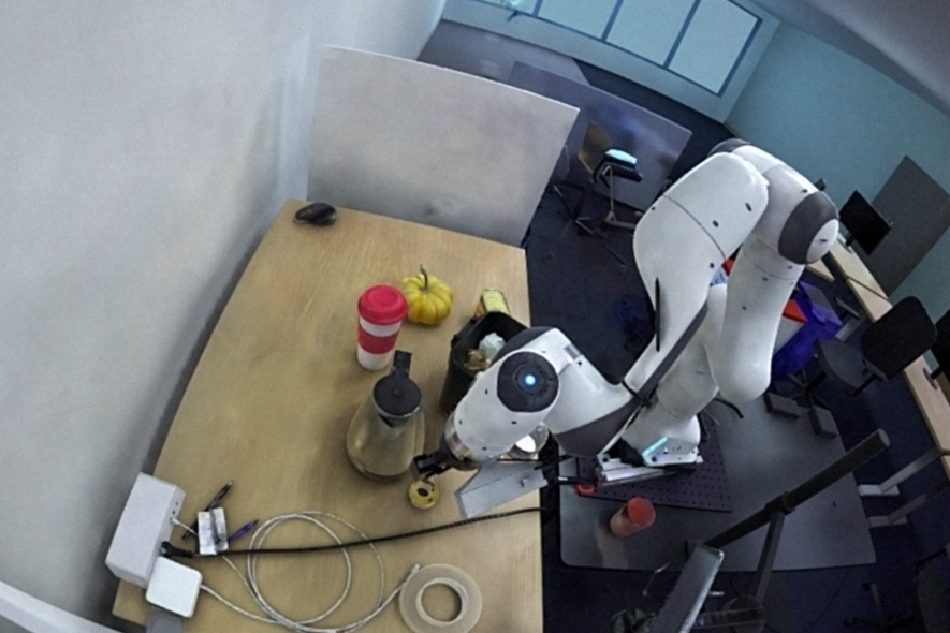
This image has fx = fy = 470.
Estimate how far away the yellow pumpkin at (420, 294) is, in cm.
113.0
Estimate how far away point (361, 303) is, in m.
0.86
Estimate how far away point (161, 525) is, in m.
0.61
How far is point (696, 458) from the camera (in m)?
1.05
